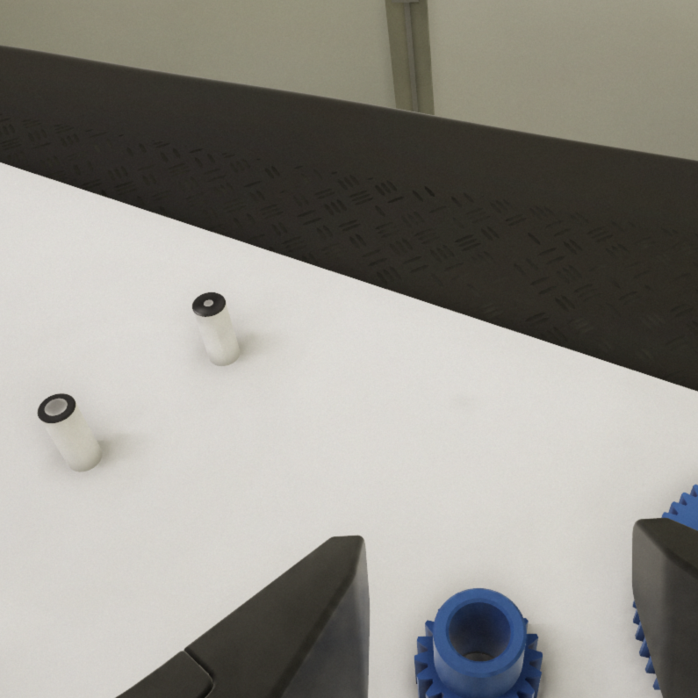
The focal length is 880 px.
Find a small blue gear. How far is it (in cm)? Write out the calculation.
Pixel: (451, 636)
Edge pixels: (414, 665), (540, 665)
Span in the image = 540 - 414 = 126 px
Real span: about 2.2 cm
Depth = focal length * real span / span in the image = 880 * 2.2 / 126 = 15.4 cm
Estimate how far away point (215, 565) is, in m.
0.178
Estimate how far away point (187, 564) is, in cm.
17.8
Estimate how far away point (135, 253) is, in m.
0.241
